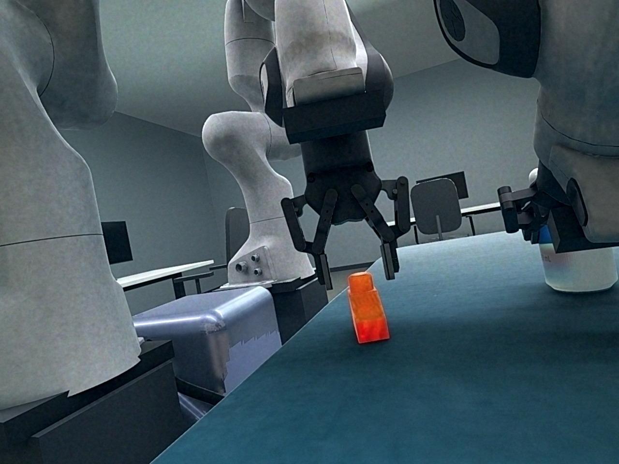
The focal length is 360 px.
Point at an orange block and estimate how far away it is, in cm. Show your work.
Location: (361, 299)
Opposite edges: (360, 272), (373, 340)
Size in pixels = √((373 − 360)² + (340 − 272)²) = 69 px
True size ≈ 7.1 cm
Depth = focal length × true size / size in pixels = 360 × 7.1 / 69 = 37.0 cm
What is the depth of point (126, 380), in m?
0.36
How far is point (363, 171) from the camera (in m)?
0.38
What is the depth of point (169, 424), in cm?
38.7
